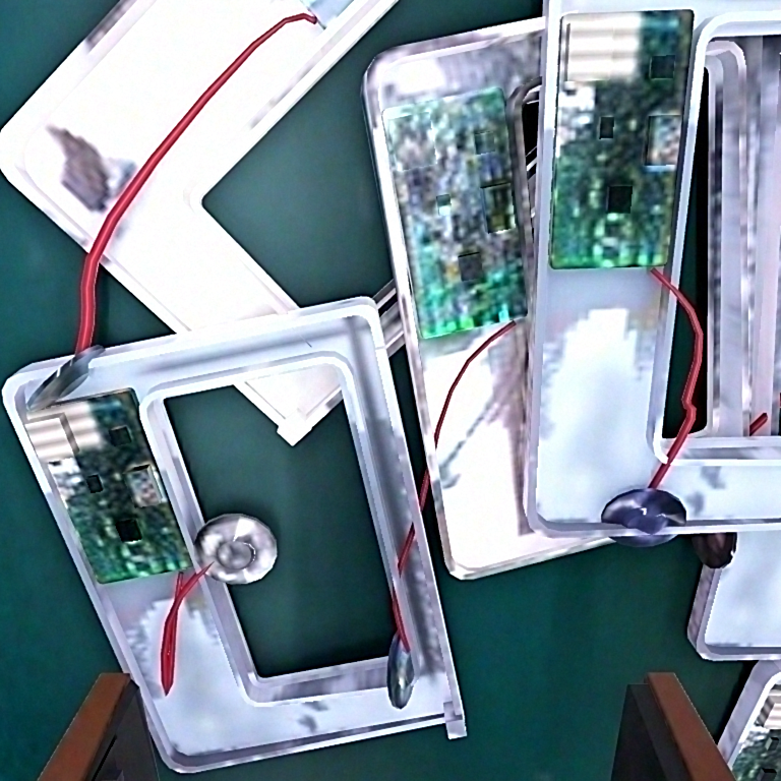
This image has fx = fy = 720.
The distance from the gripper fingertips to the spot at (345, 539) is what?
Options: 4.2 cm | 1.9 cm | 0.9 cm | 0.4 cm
4.2 cm
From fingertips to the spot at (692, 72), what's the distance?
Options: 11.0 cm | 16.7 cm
11.0 cm
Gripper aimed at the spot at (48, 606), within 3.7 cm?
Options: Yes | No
No
